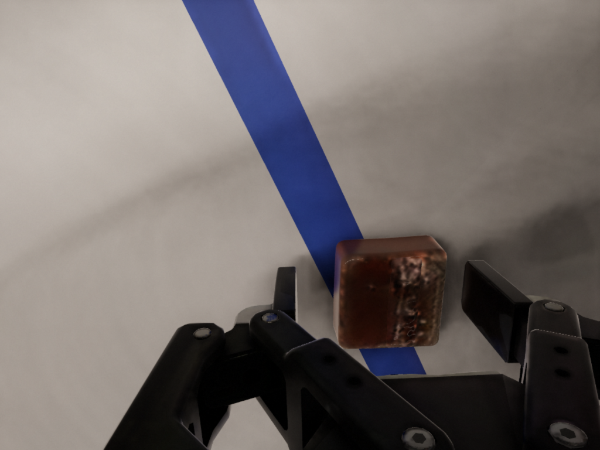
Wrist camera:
In the real scene, the small brown packet at (382, 276) and the point at (3, 101) are separated by 6.4 in, point to point.
In the real scene, the point at (239, 444) and the point at (272, 428) are separated by 0.8 in, point to point.
In the real scene, the point at (484, 276) and the point at (463, 300) are separated by 0.9 in, point to point.
In the real scene, the point at (409, 250) and the point at (406, 132) are separated by 1.9 in, point to point.
The estimated depth of the point at (3, 101) from the camera is 6.4 in.
